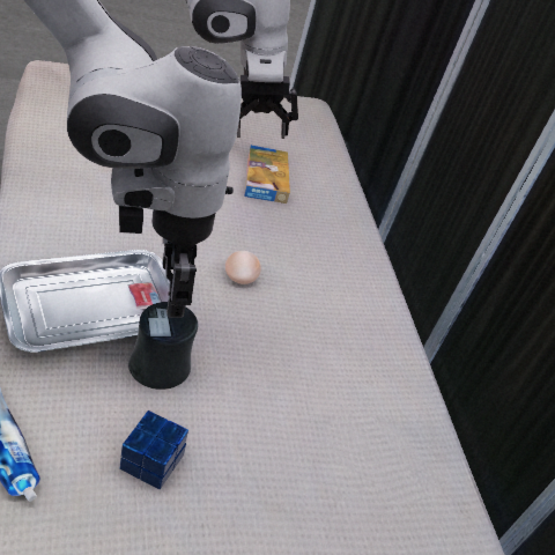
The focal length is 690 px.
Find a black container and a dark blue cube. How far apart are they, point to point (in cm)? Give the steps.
Black container: pixel (164, 345), depth ≈ 93.8 cm
Dark blue cube: pixel (158, 446), depth ≈ 86.4 cm
Difference across the image ≈ 12.0 cm
Depth difference = 93.8 - 86.4 = 7.4 cm
Straight-line distance = √(difference across the image² + depth difference²) = √(12.0² + 7.4²) = 14.1 cm
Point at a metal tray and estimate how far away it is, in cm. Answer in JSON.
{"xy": [57, 296], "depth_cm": 106.8}
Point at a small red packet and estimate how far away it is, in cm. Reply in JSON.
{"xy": [143, 290], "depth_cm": 110.6}
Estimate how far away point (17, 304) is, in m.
1.037
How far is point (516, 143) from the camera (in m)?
1.506
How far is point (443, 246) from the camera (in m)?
1.798
